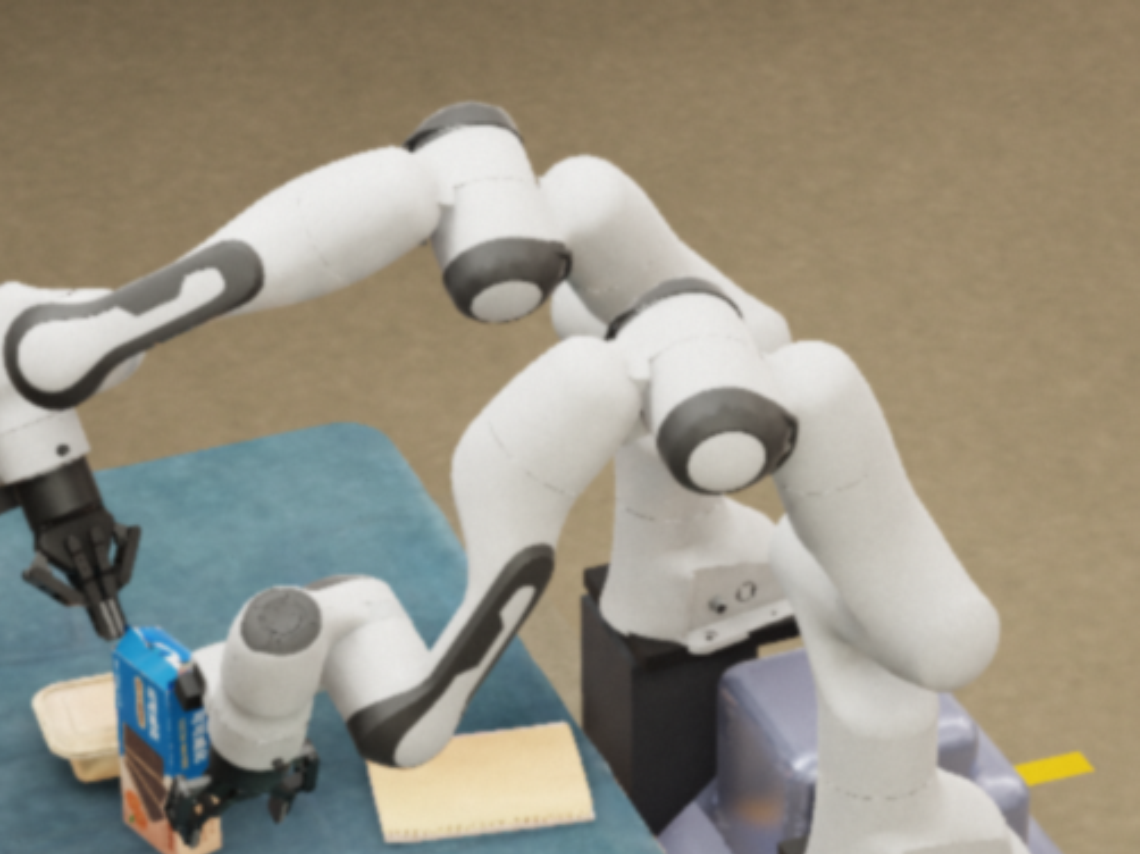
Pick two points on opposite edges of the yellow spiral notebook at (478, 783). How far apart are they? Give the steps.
True span ≈ 20.7 cm
Opposite edges: (375, 797), (583, 770)
Span in pixels = √((583 - 375)² + (797 - 770)²) = 210 px
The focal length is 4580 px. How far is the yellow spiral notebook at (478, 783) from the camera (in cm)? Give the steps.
Distance = focal length × true span / span in pixels = 4580 × 20.7 / 210 = 451.5 cm
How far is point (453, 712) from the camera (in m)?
4.00
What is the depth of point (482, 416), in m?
3.93
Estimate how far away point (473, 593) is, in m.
3.94
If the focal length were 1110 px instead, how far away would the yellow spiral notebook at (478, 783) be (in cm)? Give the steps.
Distance = focal length × true span / span in pixels = 1110 × 20.7 / 210 = 109.4 cm
